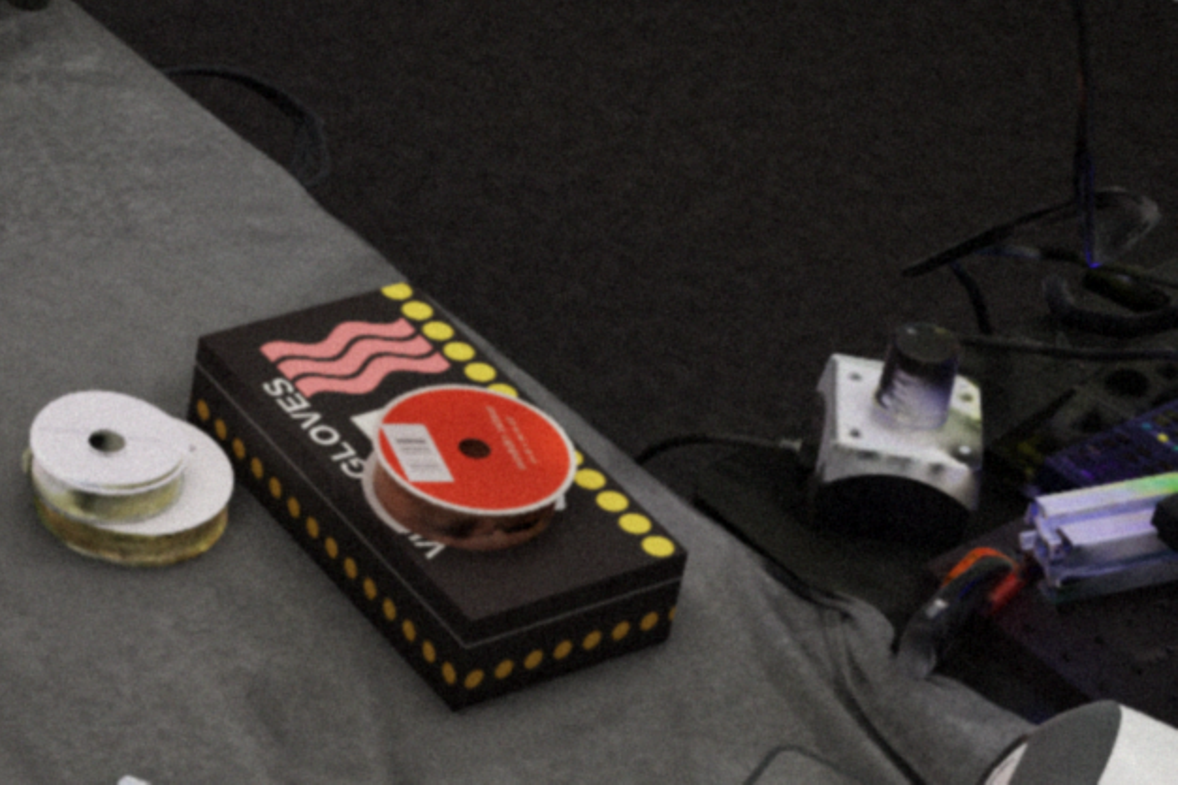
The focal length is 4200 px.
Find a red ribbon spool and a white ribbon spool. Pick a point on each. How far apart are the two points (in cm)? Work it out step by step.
Red ribbon spool: at (456, 484), depth ≈ 199.6 cm
White ribbon spool: at (93, 433), depth ≈ 205.2 cm
Gap across the image ≈ 17.9 cm
Depth gap = 205.2 - 199.6 = 5.6 cm
Distance = √(gap across the image² + depth gap²) = √(17.9² + 5.6²) = 18.8 cm
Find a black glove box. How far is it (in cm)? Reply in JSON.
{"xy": [535, 595], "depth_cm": 198.2}
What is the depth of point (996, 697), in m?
2.08
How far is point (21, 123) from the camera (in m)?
2.32
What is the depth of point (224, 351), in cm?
209.6
